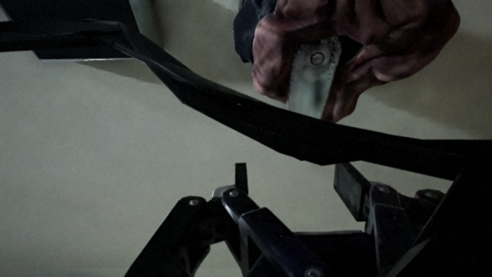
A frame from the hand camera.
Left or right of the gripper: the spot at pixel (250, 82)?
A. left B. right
A.
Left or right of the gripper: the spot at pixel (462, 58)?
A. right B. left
A.
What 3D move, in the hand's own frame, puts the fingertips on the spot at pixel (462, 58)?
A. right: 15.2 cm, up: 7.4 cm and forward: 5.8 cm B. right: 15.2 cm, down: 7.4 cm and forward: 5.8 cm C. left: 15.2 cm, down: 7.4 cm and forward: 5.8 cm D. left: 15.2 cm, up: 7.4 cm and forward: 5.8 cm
A.
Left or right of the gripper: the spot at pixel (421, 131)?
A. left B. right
B.
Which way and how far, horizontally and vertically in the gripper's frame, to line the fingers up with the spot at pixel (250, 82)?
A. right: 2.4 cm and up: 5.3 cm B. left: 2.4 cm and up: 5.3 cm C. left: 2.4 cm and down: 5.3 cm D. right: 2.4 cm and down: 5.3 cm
B.
